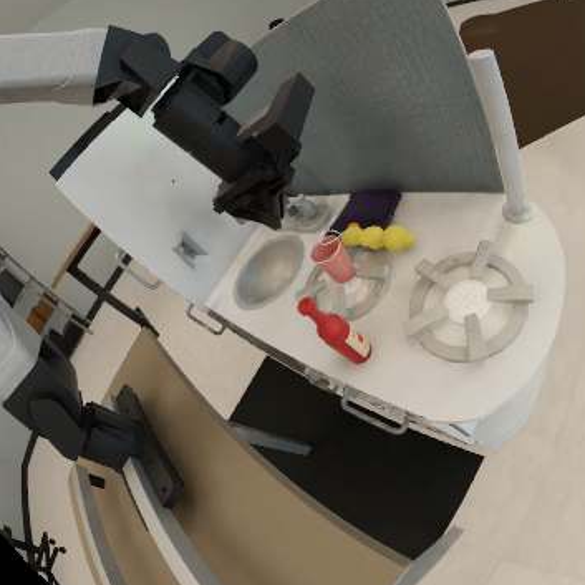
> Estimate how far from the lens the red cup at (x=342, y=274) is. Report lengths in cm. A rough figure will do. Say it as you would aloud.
Thirty-seven centimetres
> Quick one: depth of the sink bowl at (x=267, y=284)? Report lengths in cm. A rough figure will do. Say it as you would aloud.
Sixty centimetres
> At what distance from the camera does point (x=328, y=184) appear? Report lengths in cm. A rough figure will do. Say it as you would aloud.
Fifty-four centimetres
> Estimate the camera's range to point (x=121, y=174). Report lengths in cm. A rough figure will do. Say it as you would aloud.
Forty-five centimetres
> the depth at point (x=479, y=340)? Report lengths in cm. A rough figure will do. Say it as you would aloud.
Twenty-three centimetres
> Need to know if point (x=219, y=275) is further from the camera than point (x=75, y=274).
No
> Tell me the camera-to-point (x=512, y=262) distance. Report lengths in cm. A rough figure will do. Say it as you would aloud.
Twenty-seven centimetres
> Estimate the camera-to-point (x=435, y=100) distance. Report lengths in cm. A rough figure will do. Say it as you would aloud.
Twenty-six centimetres
